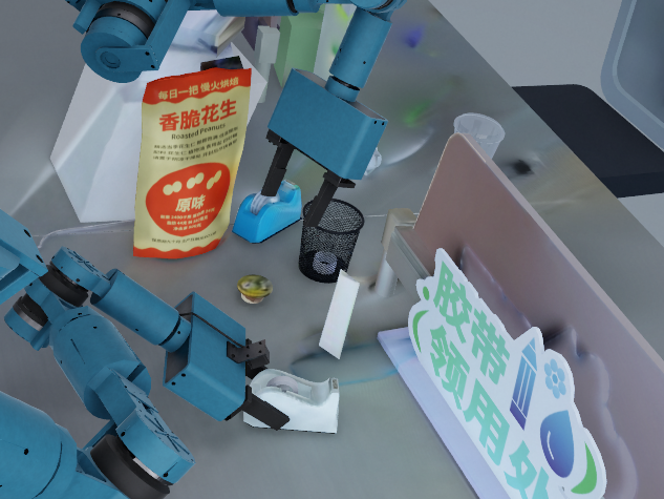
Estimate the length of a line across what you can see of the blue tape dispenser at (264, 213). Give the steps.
Actual size ≈ 12.5 cm
Edge pixels: (232, 232), (300, 193)
Size in pixels = √((300 - 232)² + (232 - 193)²) = 78 px
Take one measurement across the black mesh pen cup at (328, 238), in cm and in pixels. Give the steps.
Actual size ≈ 12.6 cm
Edge pixels: (313, 280), (342, 200)
Size in pixels = √((342 - 313)² + (280 - 200)²) = 85 px
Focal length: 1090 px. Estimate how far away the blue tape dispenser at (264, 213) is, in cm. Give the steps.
Distance from the camera = focal length × actual size / size in pixels = 1090 × 12.5 / 78 = 174.7 cm
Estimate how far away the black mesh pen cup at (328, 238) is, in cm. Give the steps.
Distance from the camera = focal length × actual size / size in pixels = 1090 × 12.6 / 85 = 161.6 cm
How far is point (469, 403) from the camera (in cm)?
138.3
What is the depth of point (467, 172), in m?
1.38
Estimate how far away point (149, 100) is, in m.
1.43
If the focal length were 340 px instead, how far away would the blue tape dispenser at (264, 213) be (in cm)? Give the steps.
Distance from the camera = focal length × actual size / size in pixels = 340 × 12.5 / 78 = 54.5 cm
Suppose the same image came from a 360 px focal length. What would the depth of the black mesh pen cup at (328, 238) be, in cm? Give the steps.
Distance from the camera = focal length × actual size / size in pixels = 360 × 12.6 / 85 = 53.4 cm
